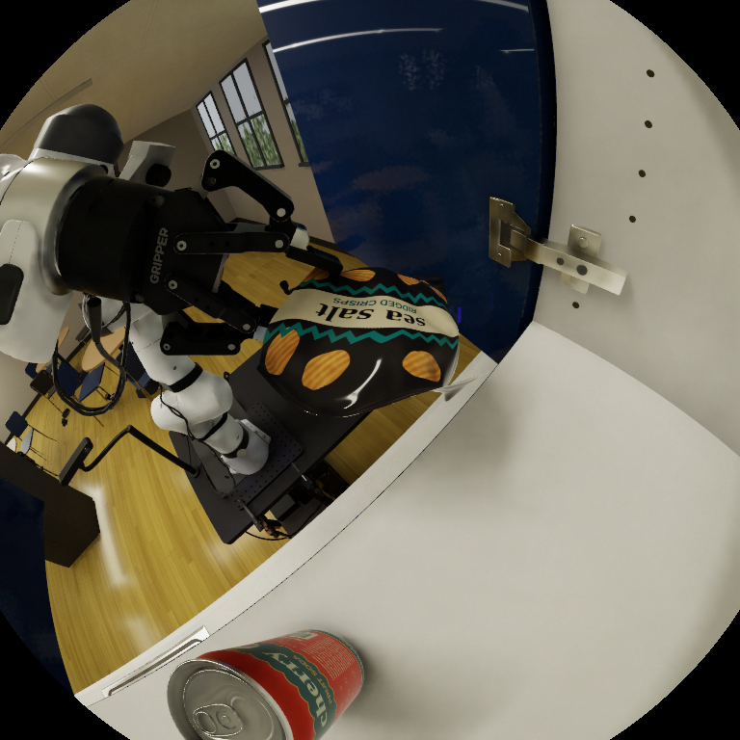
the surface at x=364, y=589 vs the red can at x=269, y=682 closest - The red can at x=269, y=682.
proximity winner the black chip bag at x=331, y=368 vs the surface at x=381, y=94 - The black chip bag at x=331, y=368.
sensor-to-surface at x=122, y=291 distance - 13cm.
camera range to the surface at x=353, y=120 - 27cm.
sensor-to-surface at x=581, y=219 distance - 15cm.
